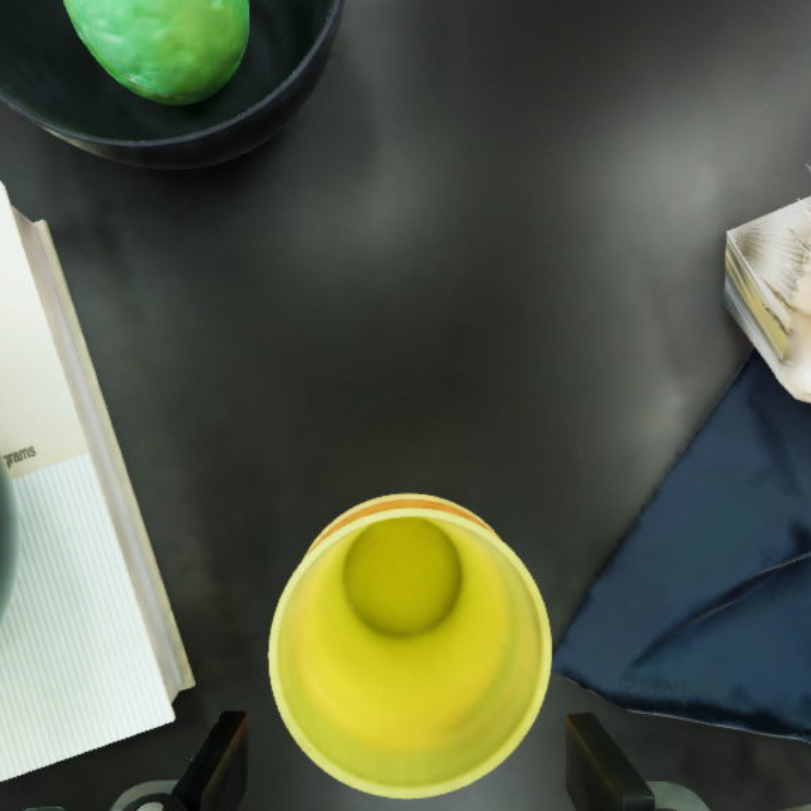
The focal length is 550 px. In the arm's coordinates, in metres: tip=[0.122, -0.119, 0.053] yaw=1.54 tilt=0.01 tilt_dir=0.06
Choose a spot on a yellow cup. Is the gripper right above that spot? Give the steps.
Yellow cup: at (382, 676)
Spot straight below the gripper: (403, 647)
Gap right in the image ≈ -0.008 m
Gap up in the image ≈ -0.002 m
Image right, in the arm's axes = (cos(yaw), sin(yaw)) = (cos(1.54), sin(1.54)) = (0.031, 1.000)
Image up, in the arm's axes = (-sin(yaw), cos(yaw)) = (-1.000, 0.031)
Move = gap right · image right + gap up · image up = -0.008 · (0.031, 1.000) + (-0.002) · (-1.000, 0.031) = (0.002, -0.008) m
Goal = tip + move = (0.122, -0.119) + (0.002, -0.008) = (0.124, -0.127) m
Distance to move = √(0.002² + (-0.008)²) = 0.008 m
Lined up (within 0.02 m)? 0.008 < 0.02, so yes
